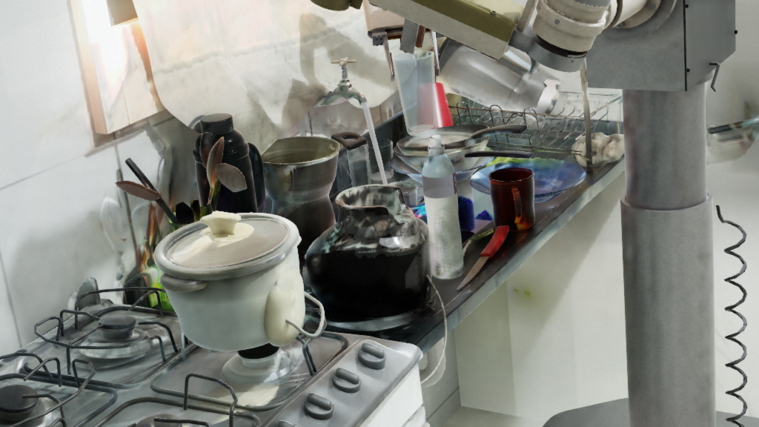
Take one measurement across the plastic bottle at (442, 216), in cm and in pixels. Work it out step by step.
True size ≈ 26.6 cm
Edges: (435, 134), (448, 279)
Size in the image = √((448 - 435)² + (279 - 134)²) = 146 px
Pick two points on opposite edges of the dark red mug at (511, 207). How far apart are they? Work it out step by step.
True size ≈ 13.3 cm
Edges: (511, 167), (512, 231)
Size in the image = √((512 - 511)² + (231 - 167)²) = 64 px
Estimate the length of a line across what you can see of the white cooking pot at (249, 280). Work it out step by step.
True size ≈ 19.1 cm
Edges: (165, 289), (300, 275)
Size in the image = √((300 - 165)² + (289 - 275)²) = 136 px
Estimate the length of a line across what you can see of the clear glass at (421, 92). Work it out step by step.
True size ≈ 6.6 cm
Edges: (399, 94), (435, 92)
Size in the image = √((435 - 399)² + (94 - 92)²) = 36 px
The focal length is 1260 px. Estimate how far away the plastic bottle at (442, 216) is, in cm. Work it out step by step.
Depth = focal length × true size / size in the image = 1260 × 26.6 / 146 = 229.6 cm
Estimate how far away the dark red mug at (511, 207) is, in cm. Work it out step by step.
Depth = focal length × true size / size in the image = 1260 × 13.3 / 64 = 261.8 cm
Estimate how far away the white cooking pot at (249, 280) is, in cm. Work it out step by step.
Depth = focal length × true size / size in the image = 1260 × 19.1 / 136 = 177.0 cm
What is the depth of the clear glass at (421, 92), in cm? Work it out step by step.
Depth = focal length × true size / size in the image = 1260 × 6.6 / 36 = 231.0 cm
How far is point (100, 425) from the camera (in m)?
1.732
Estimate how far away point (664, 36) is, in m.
1.956
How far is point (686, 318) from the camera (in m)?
2.188
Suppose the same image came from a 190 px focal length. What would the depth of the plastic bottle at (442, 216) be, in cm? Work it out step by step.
Depth = focal length × true size / size in the image = 190 × 26.6 / 146 = 34.6 cm
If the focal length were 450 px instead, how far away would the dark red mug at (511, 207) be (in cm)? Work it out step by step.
Depth = focal length × true size / size in the image = 450 × 13.3 / 64 = 93.5 cm
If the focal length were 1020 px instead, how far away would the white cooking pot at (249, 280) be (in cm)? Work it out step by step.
Depth = focal length × true size / size in the image = 1020 × 19.1 / 136 = 143.2 cm
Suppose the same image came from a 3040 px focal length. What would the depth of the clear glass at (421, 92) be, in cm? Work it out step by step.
Depth = focal length × true size / size in the image = 3040 × 6.6 / 36 = 557.3 cm
